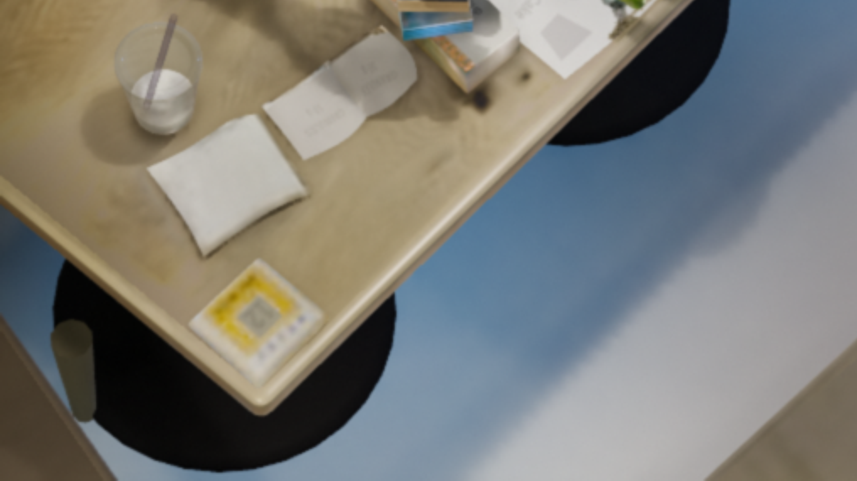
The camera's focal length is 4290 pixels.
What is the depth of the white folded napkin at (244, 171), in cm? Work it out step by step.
Real size: about 13.0 cm
Endpoints: (177, 210), (283, 149)
Apparent size = sqrt((283 - 177)^2 + (210 - 149)^2) = 122 px
Distance from the camera = focal length * real size / apparent size = 4290 * 13.0 / 122 = 457.1 cm
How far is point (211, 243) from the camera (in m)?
4.45
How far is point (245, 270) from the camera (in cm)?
444.3
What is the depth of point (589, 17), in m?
4.59
